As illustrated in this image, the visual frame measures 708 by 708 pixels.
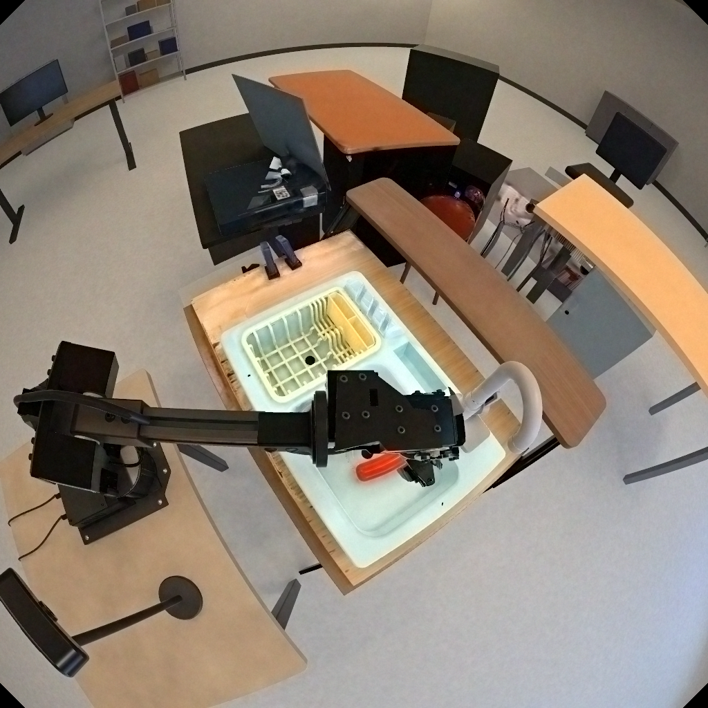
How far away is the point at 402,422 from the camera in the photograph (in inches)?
7.86

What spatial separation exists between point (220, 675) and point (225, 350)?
1.741 feet

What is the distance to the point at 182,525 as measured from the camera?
1.415ft

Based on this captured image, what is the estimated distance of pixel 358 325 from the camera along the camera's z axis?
511 mm

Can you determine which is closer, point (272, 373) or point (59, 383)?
point (59, 383)

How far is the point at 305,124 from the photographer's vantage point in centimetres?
71.5

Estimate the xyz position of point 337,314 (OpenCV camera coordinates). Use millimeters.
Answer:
(-25, -62, 518)

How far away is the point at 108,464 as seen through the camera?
360 mm

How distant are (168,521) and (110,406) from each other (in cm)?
38.8

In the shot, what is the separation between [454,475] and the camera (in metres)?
0.422

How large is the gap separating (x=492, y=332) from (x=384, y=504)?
1.034ft

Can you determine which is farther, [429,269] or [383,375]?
[429,269]

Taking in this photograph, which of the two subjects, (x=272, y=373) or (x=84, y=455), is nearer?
(x=84, y=455)

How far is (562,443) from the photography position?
436 millimetres

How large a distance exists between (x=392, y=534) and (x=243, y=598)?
0.854 ft

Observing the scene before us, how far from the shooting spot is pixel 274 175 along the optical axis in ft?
2.921

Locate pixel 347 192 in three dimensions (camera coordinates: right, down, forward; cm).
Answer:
(-1.4, -34.1, 64.6)

